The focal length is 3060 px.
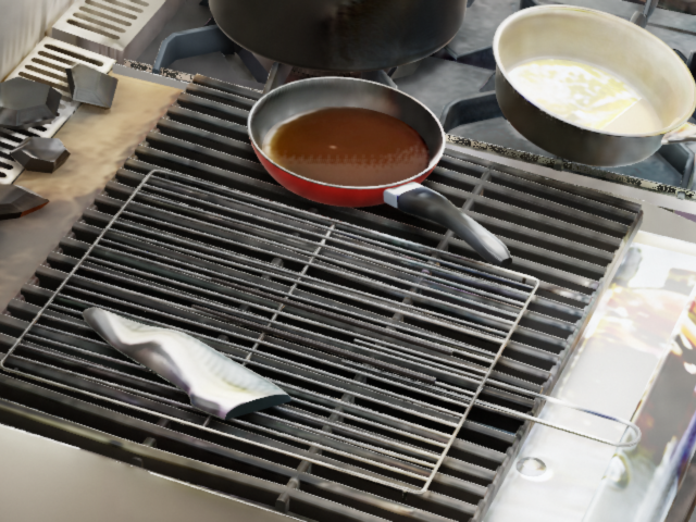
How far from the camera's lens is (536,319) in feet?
8.935

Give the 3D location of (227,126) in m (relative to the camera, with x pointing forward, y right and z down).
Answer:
(2.922, -0.115, -0.128)

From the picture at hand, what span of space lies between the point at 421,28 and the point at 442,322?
1.436ft

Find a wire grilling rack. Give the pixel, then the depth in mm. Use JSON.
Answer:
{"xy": [473, 401], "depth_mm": 2594}

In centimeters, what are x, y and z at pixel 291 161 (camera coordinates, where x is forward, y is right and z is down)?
(286.1, -5.2, -9.3)

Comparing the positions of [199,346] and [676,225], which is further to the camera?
[676,225]

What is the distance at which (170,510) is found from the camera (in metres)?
2.522

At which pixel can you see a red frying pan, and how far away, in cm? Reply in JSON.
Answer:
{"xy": [394, 147], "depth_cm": 289.1}

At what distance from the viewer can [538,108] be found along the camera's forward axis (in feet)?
9.083

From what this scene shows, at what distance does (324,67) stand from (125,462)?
630 millimetres

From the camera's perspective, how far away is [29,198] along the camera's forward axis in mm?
2802

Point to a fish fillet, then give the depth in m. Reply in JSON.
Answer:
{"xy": [174, 358], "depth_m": 2.574}

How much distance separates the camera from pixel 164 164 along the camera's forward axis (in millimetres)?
2872

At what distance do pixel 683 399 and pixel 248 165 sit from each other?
1.568 ft

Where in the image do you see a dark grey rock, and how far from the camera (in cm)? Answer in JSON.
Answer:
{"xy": [51, 153], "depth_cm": 285.6}

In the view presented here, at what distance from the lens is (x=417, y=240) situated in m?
2.815

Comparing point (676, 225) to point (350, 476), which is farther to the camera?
point (676, 225)

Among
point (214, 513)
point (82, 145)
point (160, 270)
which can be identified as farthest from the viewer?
point (82, 145)

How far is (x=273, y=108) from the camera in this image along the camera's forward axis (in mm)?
2911

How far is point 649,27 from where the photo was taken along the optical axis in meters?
3.181

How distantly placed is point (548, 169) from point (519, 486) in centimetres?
45.3
